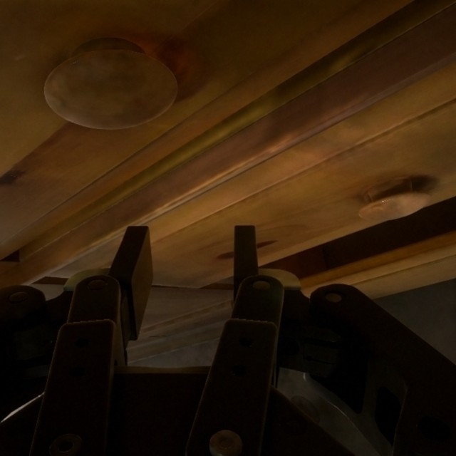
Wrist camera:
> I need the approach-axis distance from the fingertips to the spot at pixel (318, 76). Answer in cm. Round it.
8
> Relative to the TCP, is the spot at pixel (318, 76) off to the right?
yes
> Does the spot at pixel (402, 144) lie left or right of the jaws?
right
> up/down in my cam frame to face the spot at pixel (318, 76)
up
